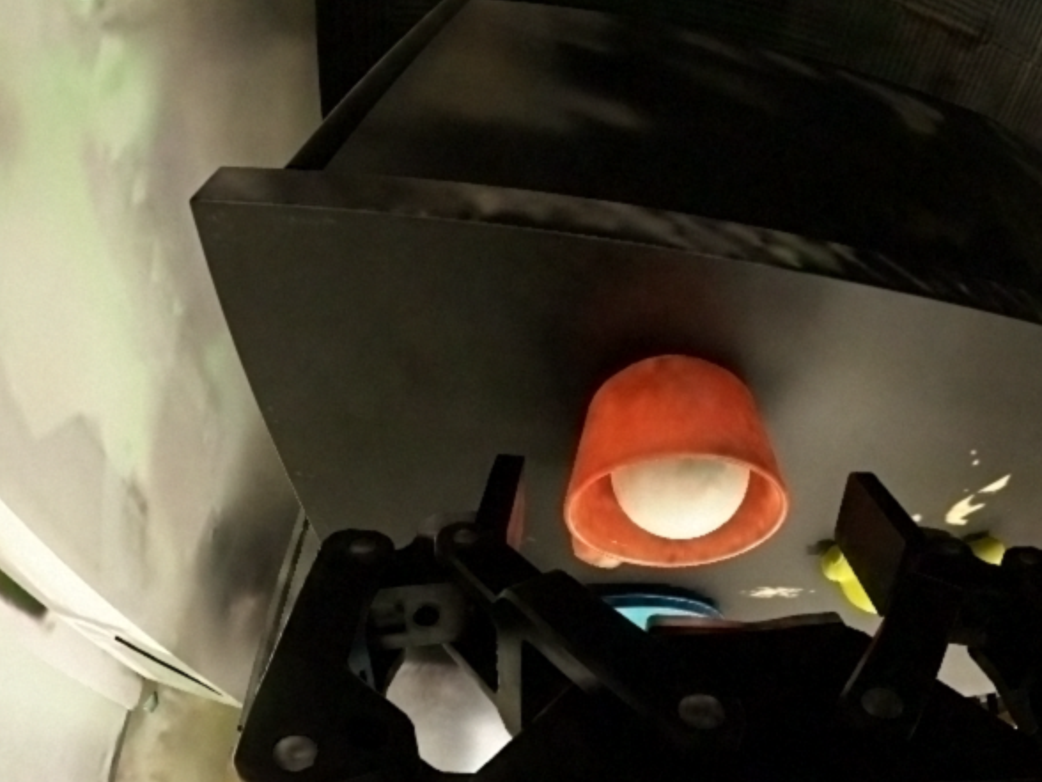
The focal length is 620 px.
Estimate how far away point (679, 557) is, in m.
0.18
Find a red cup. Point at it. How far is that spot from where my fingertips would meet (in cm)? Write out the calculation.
Where the fingertips would meet: pixel (683, 476), depth ≈ 17.1 cm
Red cup: pixel (619, 422), depth ≈ 15.2 cm
Forward = object depth - fingertip depth = 15.2 - 17.1 = -1.9 cm
Right of the fingertips ≈ -1.8 cm
Down from the fingertips ≈ -1.7 cm
Straight-line distance = √(forward² + right² + down²) = √((-1.9)² + (-1.8)² + (-1.7)²) = 3.1 cm
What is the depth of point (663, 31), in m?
0.30
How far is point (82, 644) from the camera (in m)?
0.56
